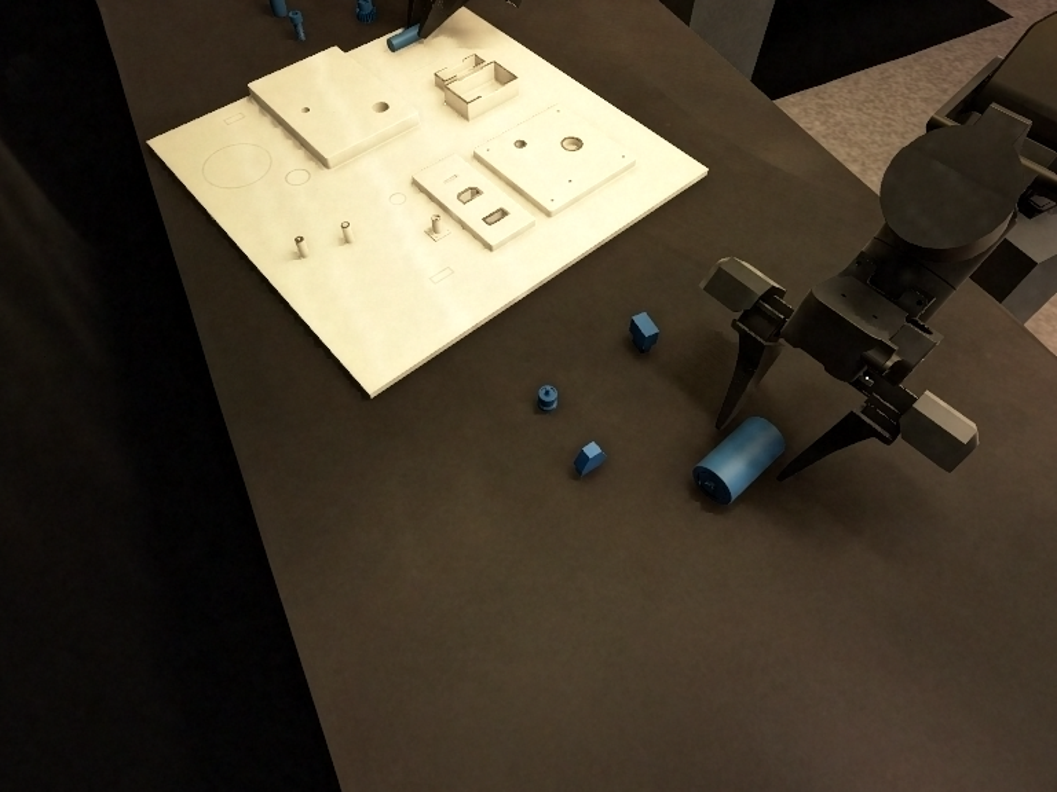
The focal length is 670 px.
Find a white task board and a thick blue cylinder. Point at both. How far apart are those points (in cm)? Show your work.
White task board: at (409, 233), depth ≈ 58.7 cm
Thick blue cylinder: at (749, 459), depth ≈ 44.5 cm
Offset in the image plane ≈ 31.2 cm
Depth offset = 58.7 − 44.5 = 14.2 cm
Distance = √(offset in the image plane² + depth offset²) = √(31.2² + 14.2²) = 34.3 cm
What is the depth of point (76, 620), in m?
0.90
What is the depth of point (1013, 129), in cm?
29.9
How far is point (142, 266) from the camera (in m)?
1.69
